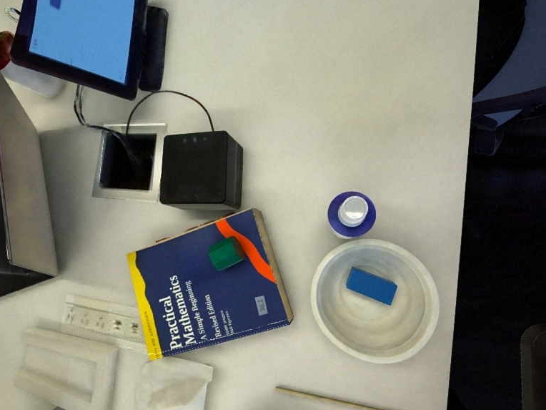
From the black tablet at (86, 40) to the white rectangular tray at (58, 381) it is 63.1 cm.
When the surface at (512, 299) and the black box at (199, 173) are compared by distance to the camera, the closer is the black box at (199, 173).
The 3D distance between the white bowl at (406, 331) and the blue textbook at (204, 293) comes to 29.2 cm.
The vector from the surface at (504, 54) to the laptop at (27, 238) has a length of 160.8 cm.
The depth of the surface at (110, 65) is 47.1 cm.
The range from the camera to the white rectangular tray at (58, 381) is 49.7 cm.
